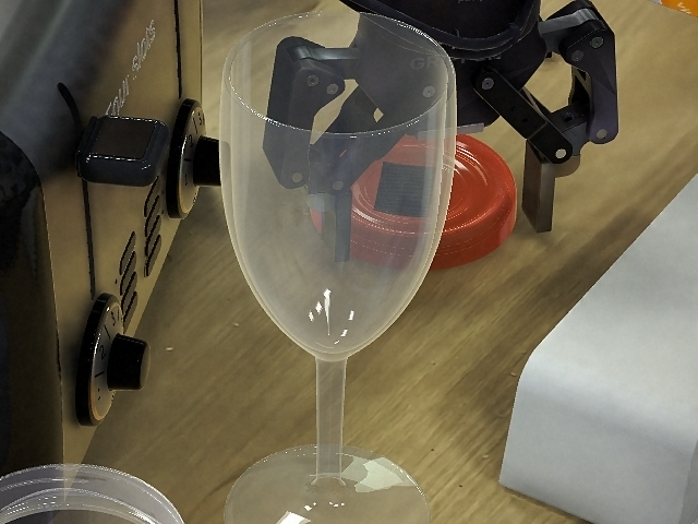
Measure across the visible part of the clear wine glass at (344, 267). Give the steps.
Real size ≈ 6.6 cm
Edge pixels: (239, 267), (429, 267)
Size in the image = 429 − 239 = 190 px
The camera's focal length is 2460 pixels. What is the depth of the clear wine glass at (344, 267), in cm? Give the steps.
Depth = focal length × real size ÷ size in the image = 2460 × 6.6 ÷ 190 = 85.5 cm
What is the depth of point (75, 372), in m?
0.923
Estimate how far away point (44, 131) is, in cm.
85.8
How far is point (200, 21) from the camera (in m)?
1.067
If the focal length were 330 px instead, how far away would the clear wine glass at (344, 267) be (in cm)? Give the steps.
Depth = focal length × real size ÷ size in the image = 330 × 6.6 ÷ 190 = 11.5 cm
